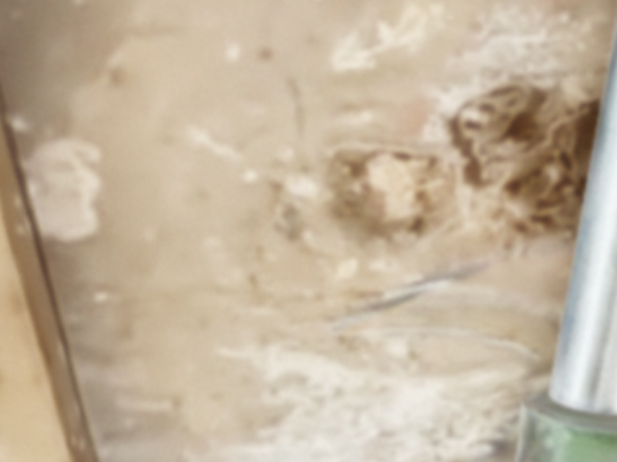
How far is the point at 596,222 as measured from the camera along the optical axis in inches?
8.65

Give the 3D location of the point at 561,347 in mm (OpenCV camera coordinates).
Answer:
(58, 27, 227)

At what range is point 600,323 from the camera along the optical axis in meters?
0.219

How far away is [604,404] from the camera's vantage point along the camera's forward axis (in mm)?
221

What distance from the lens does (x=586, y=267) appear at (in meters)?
0.221

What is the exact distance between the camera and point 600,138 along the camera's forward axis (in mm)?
221

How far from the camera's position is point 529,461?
22.6 cm

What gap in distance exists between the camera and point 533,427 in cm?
22.5

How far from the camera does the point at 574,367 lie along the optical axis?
0.223 m

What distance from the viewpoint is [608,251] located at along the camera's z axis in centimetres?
21.8
